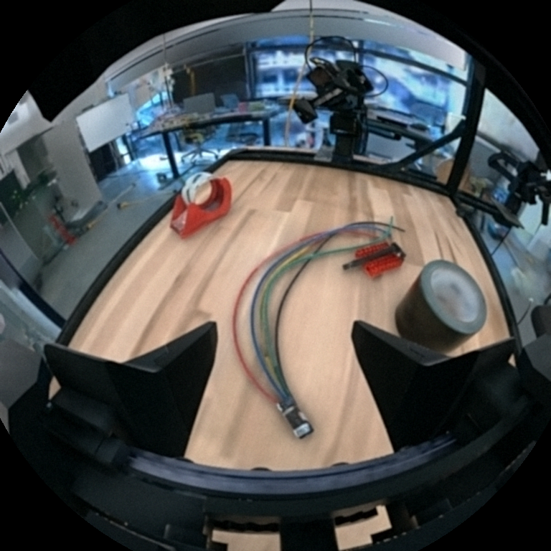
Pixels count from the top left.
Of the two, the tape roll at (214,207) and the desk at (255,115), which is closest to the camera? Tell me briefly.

The tape roll.

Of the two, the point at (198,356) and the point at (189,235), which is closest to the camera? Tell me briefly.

The point at (198,356).

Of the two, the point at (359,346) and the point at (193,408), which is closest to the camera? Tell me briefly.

The point at (193,408).

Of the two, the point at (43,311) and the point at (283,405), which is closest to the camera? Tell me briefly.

The point at (283,405).

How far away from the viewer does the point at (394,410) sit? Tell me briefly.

About 6.2 centimeters from the camera.

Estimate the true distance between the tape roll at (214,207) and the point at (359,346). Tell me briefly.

approx 40.7 centimeters

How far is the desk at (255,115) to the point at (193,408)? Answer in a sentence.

It comes to 194.4 centimeters.

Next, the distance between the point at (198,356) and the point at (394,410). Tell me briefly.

About 8.0 centimeters.

